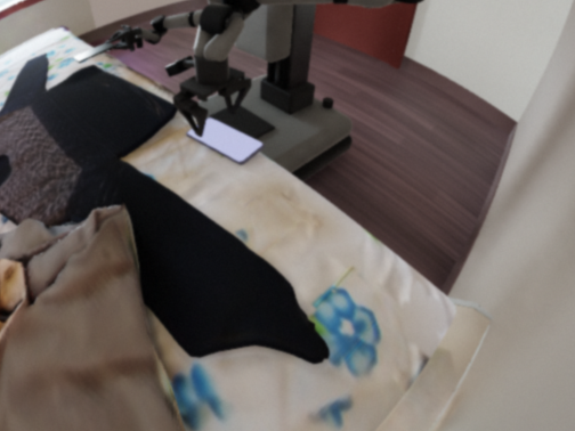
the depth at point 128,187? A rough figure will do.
about 47 centimetres
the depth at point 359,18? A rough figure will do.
about 181 centimetres
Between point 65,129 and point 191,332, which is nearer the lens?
point 191,332
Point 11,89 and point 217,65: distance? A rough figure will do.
about 91 centimetres
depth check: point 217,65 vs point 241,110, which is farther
point 241,110
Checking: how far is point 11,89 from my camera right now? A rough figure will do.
about 71 centimetres
